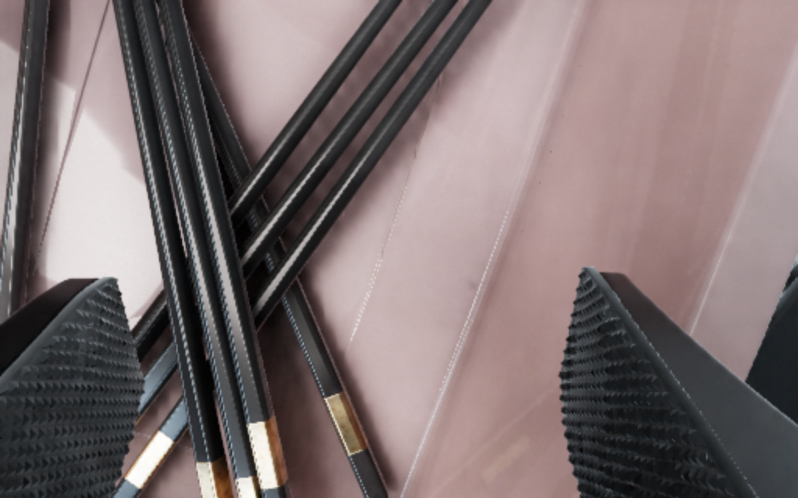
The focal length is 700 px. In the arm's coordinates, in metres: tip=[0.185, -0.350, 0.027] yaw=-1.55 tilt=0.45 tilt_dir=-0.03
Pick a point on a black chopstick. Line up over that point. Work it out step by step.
Black chopstick: at (331, 394)
Going straight down, the gripper lands at: (367, 230)
Gap right in the picture ≈ -0.010 m
Gap up in the picture ≈ -0.049 m
Picture right, in the arm's axes = (cos(yaw), sin(yaw)) = (cos(-1.55), sin(-1.55)) = (0.021, -1.000)
Picture up, in the arm's axes = (-sin(yaw), cos(yaw)) = (1.000, 0.021)
Move = gap right · picture right + gap up · picture up = -0.010 · (0.021, -1.000) + (-0.049) · (1.000, 0.021) = (-0.049, 0.009) m
Target = tip + move = (0.185, -0.350) + (-0.049, 0.009) = (0.136, -0.341) m
Distance to move = √((-0.049)² + 0.009²) = 0.050 m
Lined up before the move (within 0.02 m)? 0.050 ≥ 0.02, so no
